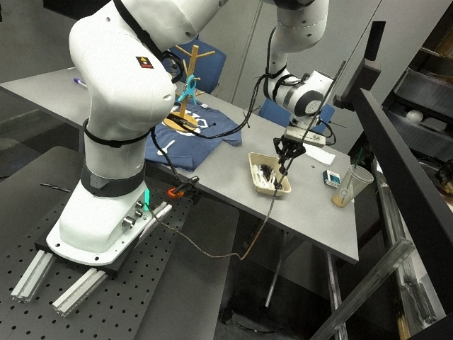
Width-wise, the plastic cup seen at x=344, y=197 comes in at 7.1 cm.
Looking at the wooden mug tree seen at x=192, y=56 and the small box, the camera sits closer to the wooden mug tree.
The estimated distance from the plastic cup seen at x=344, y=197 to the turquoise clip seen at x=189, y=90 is 76.3 cm.
